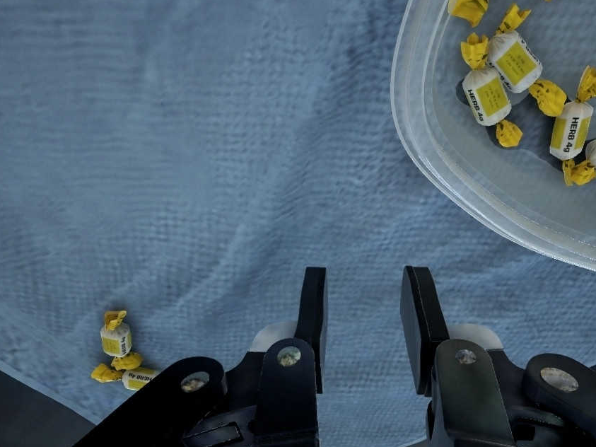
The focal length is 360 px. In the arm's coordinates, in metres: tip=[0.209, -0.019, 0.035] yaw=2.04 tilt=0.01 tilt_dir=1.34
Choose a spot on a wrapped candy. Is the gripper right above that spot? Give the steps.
Wrapped candy: at (577, 122)
Going straight down, the gripper lands at: (358, 199)
Error right in the image ≈ 0.097 m
Error up in the image ≈ 0.044 m
Image right, in the arm's axes = (cos(yaw), sin(yaw)) = (cos(2.04), sin(2.04)) = (-0.452, 0.892)
Image up, in the arm's axes = (-sin(yaw), cos(yaw)) = (-0.892, -0.452)
Move = error right · image right + error up · image up = 0.097 · (-0.452, 0.892) + 0.044 · (-0.892, -0.452) = (-0.083, 0.067) m
Target = tip + move = (0.209, -0.019) + (-0.083, 0.067) = (0.126, 0.048) m
Length of the move = √((-0.083)² + 0.067²) = 0.107 m
Lined up (within 0.02 m)? 0.107 ≥ 0.02, so no
